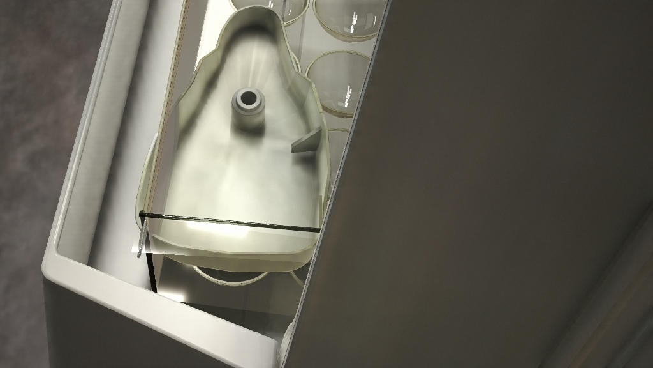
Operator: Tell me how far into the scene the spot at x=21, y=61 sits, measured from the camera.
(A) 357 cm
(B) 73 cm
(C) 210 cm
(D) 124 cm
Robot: (C)
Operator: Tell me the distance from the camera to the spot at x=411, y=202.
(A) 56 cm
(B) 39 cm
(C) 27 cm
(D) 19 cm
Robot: (C)
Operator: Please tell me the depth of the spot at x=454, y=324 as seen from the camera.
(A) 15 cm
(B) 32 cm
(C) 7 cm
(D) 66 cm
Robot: (B)
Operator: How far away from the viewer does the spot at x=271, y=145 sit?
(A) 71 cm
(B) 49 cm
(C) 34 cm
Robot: (B)
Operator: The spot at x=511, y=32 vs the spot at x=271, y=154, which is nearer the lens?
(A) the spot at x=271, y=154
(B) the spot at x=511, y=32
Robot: (B)
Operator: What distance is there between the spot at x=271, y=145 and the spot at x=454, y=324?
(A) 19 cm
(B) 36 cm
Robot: (A)
